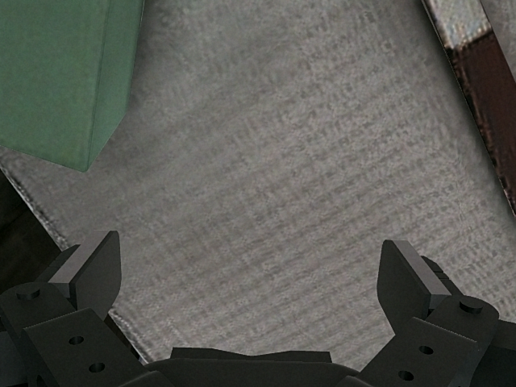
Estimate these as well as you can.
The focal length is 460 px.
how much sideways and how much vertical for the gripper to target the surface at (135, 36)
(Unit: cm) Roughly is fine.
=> 5 to the left / 7 up
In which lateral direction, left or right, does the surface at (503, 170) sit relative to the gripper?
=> right
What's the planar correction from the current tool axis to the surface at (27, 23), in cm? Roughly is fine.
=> 8 to the left / 7 up
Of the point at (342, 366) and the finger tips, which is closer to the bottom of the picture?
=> the point at (342, 366)
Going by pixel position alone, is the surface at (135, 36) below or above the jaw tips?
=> above
